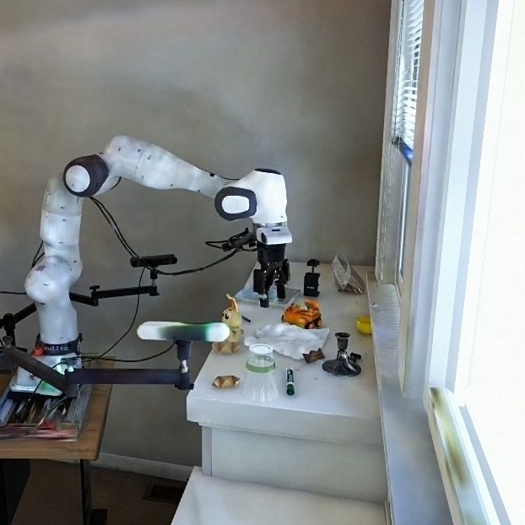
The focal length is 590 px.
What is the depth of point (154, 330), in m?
1.096
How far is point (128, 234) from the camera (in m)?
2.557
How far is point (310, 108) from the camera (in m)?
2.244
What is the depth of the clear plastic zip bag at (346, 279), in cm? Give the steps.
Physical span ≈ 14.1 cm
Opposite edges: (332, 260), (357, 294)
Span in pixels = √((357 - 332)² + (294 - 260)²) = 42 px
Distance from the camera = focal length × physical span / span in pixels = 590 × 14.1 / 42 = 198.1 cm
